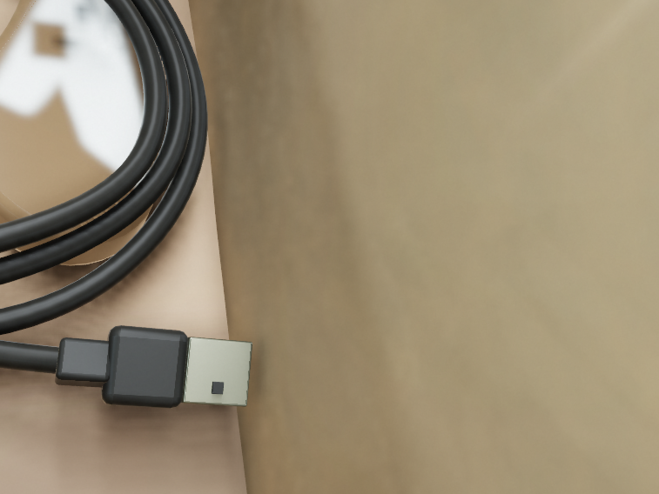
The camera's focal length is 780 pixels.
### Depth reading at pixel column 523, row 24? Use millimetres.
Pixel column 523, row 24 sits about 80 mm away.

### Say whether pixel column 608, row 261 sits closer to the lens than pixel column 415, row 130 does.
Yes

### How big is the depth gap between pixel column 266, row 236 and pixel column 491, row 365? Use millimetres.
Estimated 64 mm.

